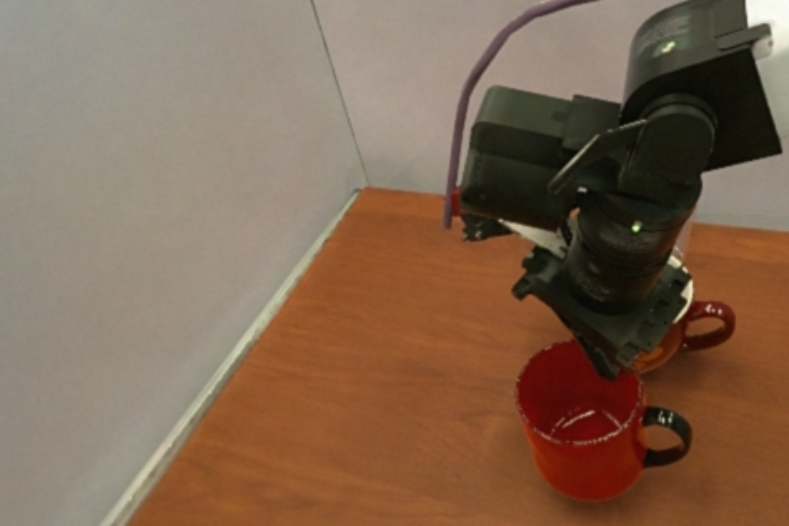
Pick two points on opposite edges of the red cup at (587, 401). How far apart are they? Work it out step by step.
Real size: about 11.2 cm
Opposite edges: (554, 343), (634, 482)
Apparent size = sqrt((634 - 554)^2 + (482 - 343)^2) = 160 px
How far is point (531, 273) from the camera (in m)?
0.470
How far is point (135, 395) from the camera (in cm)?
68.3
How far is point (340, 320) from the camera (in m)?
0.759
